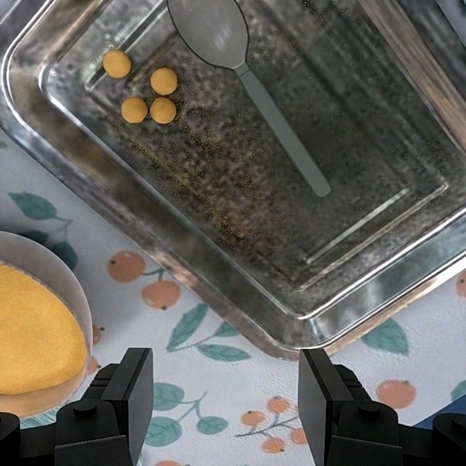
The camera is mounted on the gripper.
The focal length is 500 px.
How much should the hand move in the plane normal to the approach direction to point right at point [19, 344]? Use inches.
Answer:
Left: 4.5 in, then down: 1.4 in
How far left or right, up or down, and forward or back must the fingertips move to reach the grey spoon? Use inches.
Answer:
Right: 0.1 in, then up: 5.2 in, then forward: 4.0 in
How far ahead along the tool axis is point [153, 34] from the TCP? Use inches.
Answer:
4.1 in
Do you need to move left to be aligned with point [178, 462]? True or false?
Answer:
True
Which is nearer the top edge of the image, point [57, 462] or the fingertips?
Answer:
The fingertips
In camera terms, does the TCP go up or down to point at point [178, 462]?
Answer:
Down
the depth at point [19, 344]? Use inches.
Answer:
11.1 in
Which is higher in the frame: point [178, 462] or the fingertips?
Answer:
The fingertips
